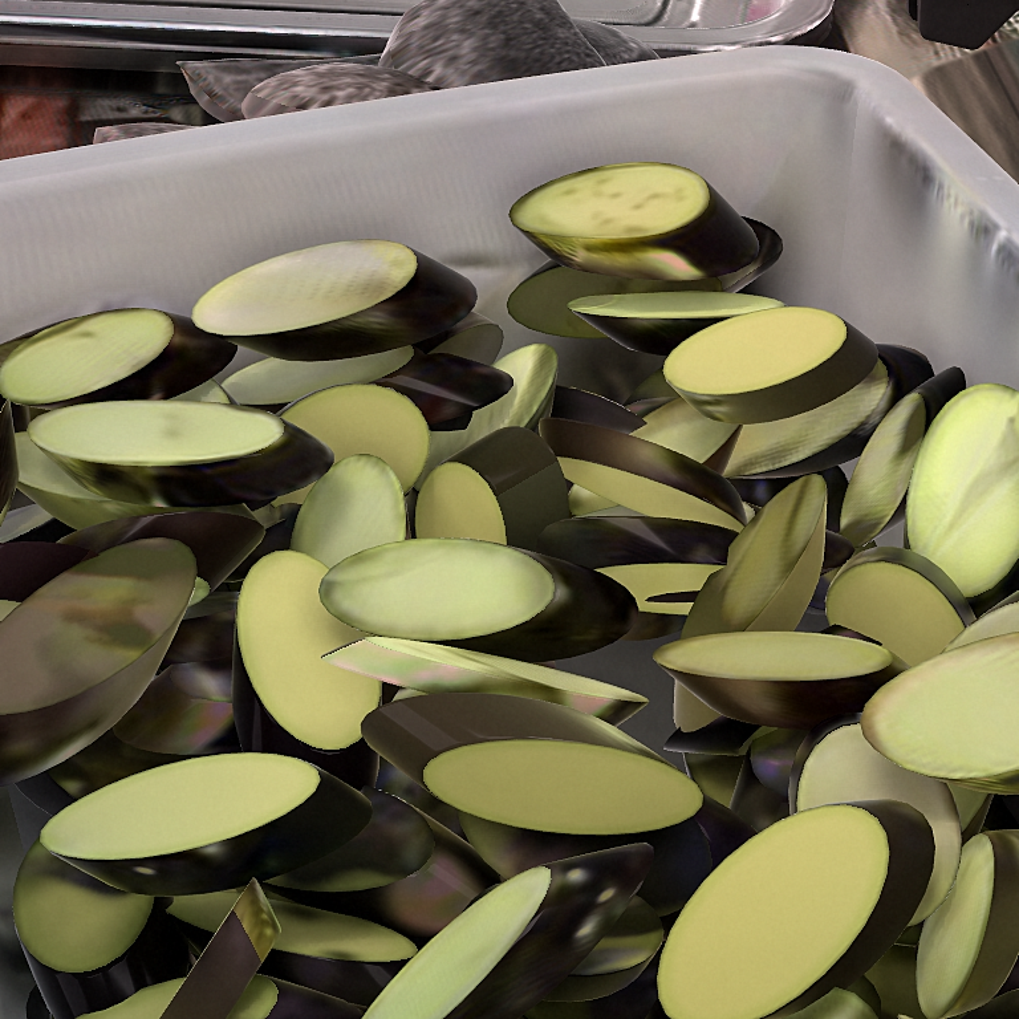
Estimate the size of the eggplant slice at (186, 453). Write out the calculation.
True size ≈ 5.3 cm
Edges: (40, 449), (334, 459)
Size in the image = √((334 - 40)² + (459 - 449)²) = 294 px
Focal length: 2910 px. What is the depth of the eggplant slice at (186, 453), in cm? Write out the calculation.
Distance from the camera = focal length · true size / size in the image = 2910 · 5.3 / 294 = 52.5 cm
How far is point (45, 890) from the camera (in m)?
0.489
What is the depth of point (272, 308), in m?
0.564
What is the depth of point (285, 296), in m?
0.568
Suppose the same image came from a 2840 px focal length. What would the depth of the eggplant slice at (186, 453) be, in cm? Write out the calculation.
Distance from the camera = focal length · true size / size in the image = 2840 · 5.3 / 294 = 51.2 cm
